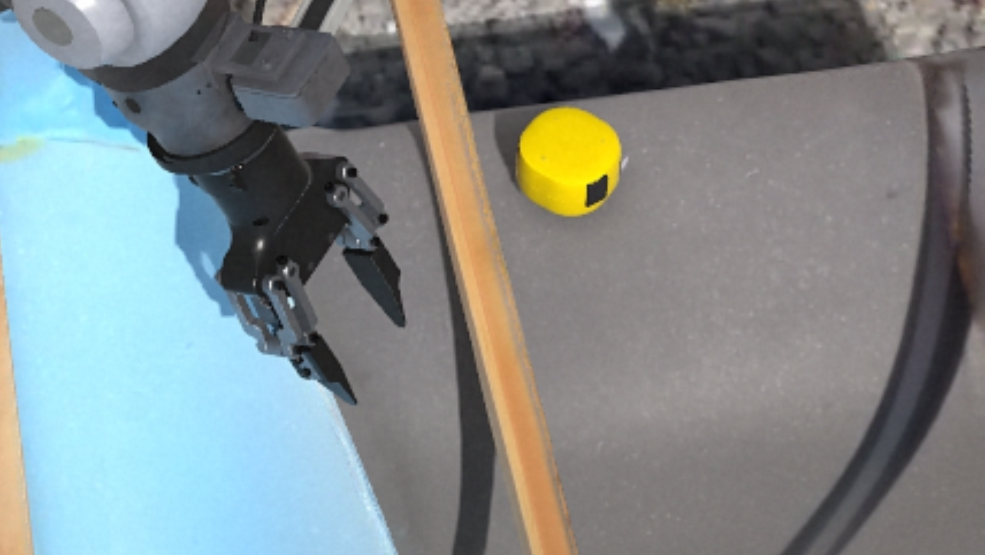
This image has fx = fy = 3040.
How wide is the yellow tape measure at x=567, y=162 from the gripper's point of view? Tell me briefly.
About 7 cm, judging by the image.
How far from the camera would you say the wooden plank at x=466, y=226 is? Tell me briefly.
Somewhere near 183 cm.
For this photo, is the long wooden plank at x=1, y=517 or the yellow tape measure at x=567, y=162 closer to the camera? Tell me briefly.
The long wooden plank, by the look of it.
